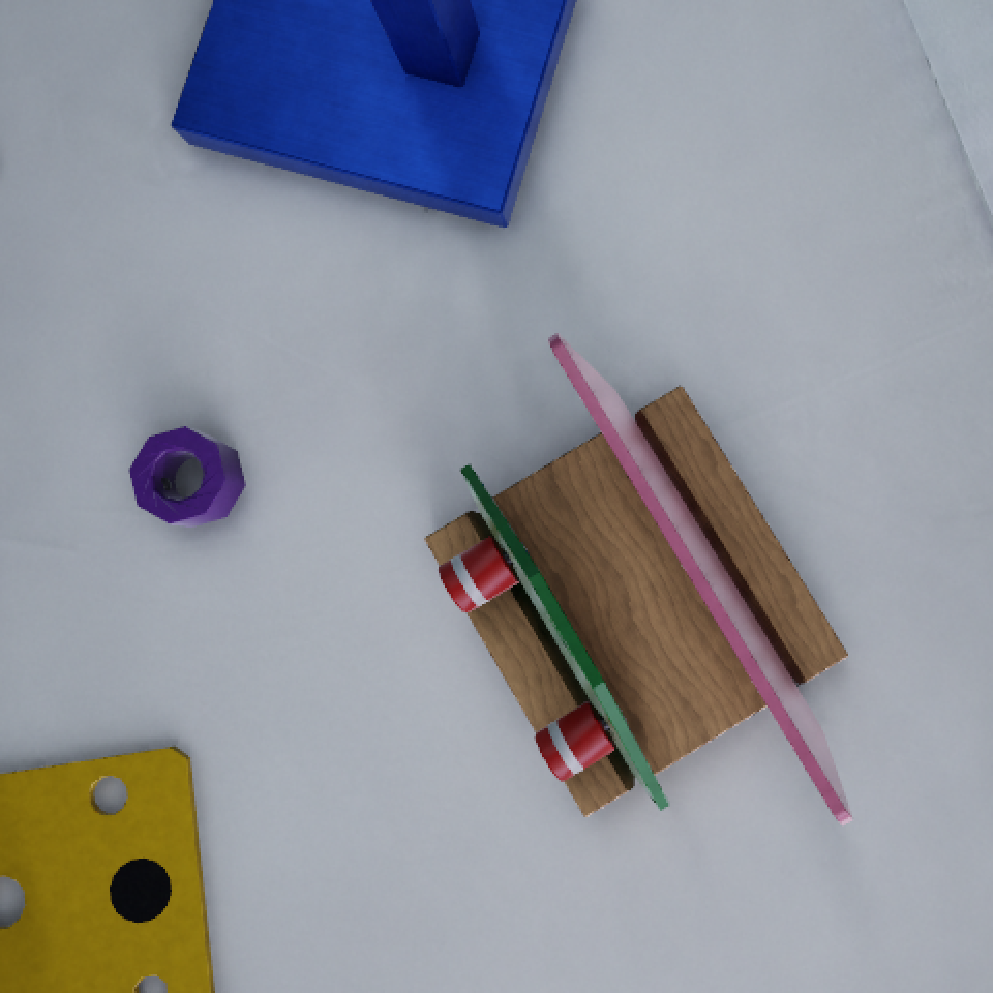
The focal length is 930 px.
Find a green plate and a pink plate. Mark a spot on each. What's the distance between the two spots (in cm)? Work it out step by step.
Green plate: at (619, 733), depth ≈ 27.8 cm
Pink plate: at (818, 764), depth ≈ 26.8 cm
Difference across the image ≈ 5.8 cm
Depth difference = 27.8 - 26.8 = 1.0 cm
Total distance = sqrt(difference across the image^2 + depth difference^2) = sqrt(5.8^2 + 1.0^2) = 5.9 cm
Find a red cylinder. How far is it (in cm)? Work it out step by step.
Position in the image: (561, 747)
Opposite edges: (560, 717), (590, 765)
Apparent size = sqrt((590 - 560)^2 + (765 - 717)^2) = 57 px
Physical size ≈ 2.1 cm
Depth = focal length * physical size / apparent size = 930 * 2.1 / 57 = 34.3 cm
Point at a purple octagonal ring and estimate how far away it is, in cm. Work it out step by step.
Position in the image: (218, 489)
Opposite edges: (163, 519), (210, 436)
Apparent size = sqrt((210 - 163)^2 + (519 - 436)^2) = 95 px
Physical size ≈ 4.0 cm
Depth = focal length * physical size / apparent size = 930 * 4.0 / 95 = 39.2 cm
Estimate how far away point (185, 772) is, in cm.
39.9
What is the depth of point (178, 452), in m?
0.400
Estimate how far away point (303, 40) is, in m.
0.418
